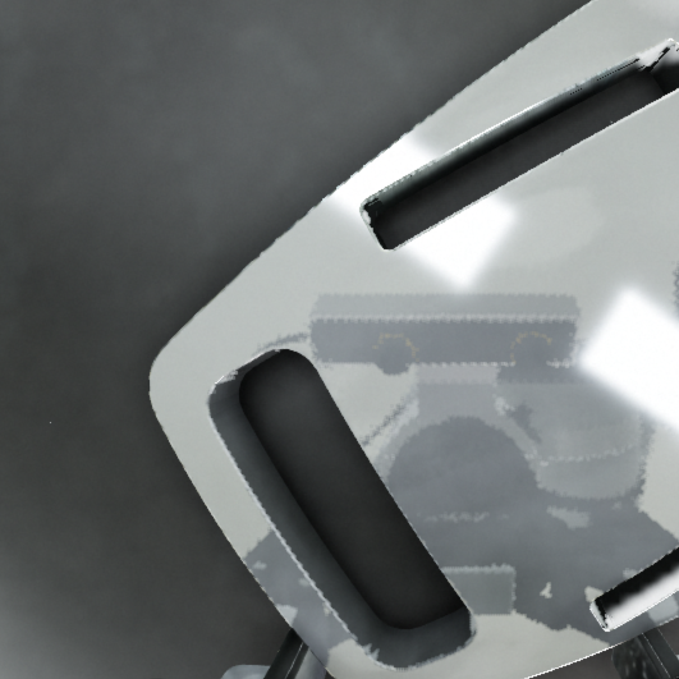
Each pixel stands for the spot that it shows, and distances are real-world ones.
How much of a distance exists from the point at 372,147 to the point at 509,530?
101 millimetres

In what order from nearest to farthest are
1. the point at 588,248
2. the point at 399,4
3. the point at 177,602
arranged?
the point at 588,248 < the point at 399,4 < the point at 177,602

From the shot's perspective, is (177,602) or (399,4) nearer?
(399,4)

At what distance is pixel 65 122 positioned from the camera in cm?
14.9

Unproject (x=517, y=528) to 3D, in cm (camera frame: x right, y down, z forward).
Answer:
(3.9, 4.5, 10.7)

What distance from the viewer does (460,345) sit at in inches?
4.20

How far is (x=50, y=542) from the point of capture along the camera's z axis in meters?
0.16

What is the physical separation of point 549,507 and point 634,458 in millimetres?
23

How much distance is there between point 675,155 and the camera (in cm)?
9.2

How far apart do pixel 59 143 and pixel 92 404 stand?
0.283 ft

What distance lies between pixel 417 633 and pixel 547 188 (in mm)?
126

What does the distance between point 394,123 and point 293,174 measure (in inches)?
1.20

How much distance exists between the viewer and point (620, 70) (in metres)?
0.10

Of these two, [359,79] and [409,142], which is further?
[359,79]

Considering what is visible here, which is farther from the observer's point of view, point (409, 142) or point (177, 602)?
point (177, 602)

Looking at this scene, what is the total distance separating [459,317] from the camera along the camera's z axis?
4.18 inches

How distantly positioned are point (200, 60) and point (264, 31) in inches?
0.86

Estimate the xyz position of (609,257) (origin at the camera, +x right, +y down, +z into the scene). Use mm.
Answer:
(58, -17, 98)

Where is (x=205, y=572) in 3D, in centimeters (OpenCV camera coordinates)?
(-4.5, 7.4, 14.9)

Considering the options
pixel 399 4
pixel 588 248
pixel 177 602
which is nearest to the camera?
pixel 588 248

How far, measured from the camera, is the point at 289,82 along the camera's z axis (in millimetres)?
131

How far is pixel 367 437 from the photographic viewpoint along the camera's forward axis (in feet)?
0.37

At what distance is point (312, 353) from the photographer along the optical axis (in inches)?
4.47
